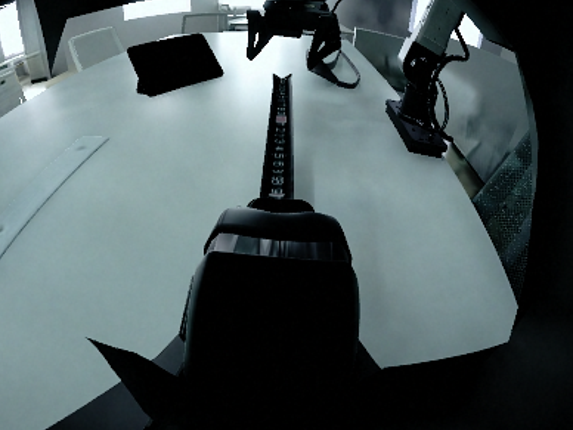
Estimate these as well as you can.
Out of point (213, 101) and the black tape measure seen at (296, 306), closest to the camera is the black tape measure seen at (296, 306).
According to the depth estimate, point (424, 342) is 19.3 cm from the camera.
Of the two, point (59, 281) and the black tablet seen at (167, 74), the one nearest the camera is point (59, 281).
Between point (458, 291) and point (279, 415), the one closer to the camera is point (279, 415).
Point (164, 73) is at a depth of 54.8 cm.
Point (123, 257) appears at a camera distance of 22.6 cm.
